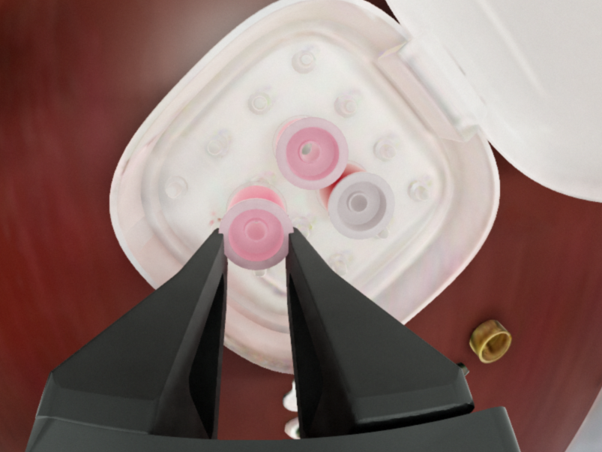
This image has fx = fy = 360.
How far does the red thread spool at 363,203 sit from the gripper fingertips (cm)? 4 cm.
